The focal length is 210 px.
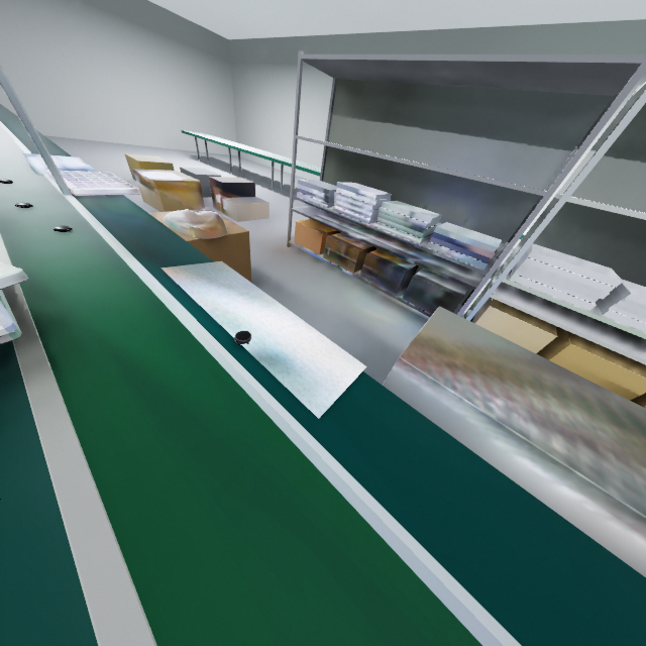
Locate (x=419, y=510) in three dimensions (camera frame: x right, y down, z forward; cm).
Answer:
(17.2, 33.4, 38.0)

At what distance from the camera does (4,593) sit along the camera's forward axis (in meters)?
0.253

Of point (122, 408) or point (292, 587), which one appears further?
point (122, 408)

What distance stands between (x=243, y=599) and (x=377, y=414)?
356mm

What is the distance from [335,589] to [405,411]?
331mm

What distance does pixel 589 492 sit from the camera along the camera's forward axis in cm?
48.3

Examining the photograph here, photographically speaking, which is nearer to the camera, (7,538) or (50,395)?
(7,538)

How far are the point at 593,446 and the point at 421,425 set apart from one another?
18.14 inches

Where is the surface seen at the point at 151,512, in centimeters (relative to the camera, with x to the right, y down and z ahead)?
(-26.3, 29.1, 32.7)

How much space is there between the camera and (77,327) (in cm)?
55.5

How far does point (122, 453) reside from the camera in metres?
0.375

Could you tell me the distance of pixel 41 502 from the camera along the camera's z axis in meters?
0.313

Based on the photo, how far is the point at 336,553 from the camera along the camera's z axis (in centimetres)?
32.6

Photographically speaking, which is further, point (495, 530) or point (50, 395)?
point (50, 395)

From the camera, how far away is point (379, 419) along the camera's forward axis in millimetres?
497

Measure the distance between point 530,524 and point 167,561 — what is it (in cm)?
60.6

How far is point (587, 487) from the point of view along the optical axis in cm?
48.2
